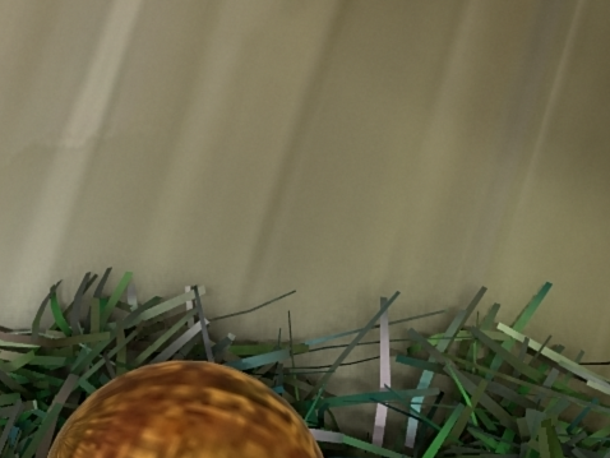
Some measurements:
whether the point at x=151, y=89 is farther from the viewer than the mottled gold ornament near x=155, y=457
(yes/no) Yes
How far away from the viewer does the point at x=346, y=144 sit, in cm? 22.0 centimeters
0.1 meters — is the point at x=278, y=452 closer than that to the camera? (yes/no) No
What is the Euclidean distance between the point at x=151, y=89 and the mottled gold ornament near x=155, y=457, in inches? 3.8 inches
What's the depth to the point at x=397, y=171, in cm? 22.1 centimeters
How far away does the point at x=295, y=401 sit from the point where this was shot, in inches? 7.7 inches
